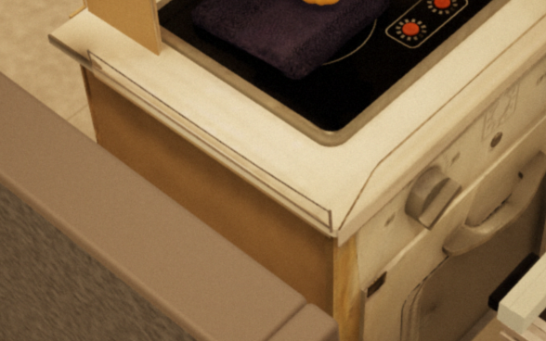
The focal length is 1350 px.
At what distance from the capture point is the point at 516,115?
101.9 centimetres

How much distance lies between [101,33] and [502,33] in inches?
11.44

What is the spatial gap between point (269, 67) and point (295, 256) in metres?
0.138

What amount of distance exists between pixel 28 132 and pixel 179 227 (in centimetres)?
9.3

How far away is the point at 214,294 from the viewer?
0.567 metres

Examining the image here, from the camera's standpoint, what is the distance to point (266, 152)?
906mm

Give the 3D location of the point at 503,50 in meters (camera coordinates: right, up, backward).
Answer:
(0.156, 0.081, -0.910)

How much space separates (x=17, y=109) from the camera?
2.097 feet

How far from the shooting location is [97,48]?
0.976 m

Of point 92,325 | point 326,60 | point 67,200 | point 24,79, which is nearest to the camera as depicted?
point 67,200

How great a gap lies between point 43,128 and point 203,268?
0.371ft

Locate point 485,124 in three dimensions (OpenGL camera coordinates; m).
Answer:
(0.154, 0.033, -0.980)

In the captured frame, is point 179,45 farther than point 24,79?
No

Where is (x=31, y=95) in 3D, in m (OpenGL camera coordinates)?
(-0.115, 0.036, -0.645)

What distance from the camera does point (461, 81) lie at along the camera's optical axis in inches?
37.00

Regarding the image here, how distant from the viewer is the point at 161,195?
0.602 meters

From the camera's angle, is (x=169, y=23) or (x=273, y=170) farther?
(x=169, y=23)

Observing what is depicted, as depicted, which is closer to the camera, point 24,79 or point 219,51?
point 219,51

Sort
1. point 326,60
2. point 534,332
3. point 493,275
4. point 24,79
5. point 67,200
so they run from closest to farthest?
point 67,200
point 534,332
point 326,60
point 493,275
point 24,79

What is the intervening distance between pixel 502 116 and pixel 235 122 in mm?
209

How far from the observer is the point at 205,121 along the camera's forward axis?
36.46 inches

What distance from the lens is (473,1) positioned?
0.984 m

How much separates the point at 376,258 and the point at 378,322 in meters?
0.077
